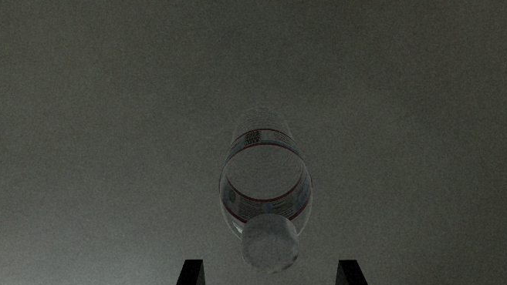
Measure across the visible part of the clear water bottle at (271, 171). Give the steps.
True size ~ 5.8 cm
Edges: (220, 174), (308, 169)
Size in pixels = sqrt((308 - 220)**2 + (174 - 169)**2) = 88 px
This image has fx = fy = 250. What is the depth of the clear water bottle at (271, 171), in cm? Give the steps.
Distance from the camera = focal length * true size / size in pixels = 250 * 5.8 / 88 = 16.5 cm
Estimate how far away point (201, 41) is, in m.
0.270
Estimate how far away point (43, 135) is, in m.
0.305
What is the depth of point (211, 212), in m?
0.341
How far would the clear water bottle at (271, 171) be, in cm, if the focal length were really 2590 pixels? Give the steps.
Distance from the camera = focal length * true size / size in pixels = 2590 * 5.8 / 88 = 170.7 cm
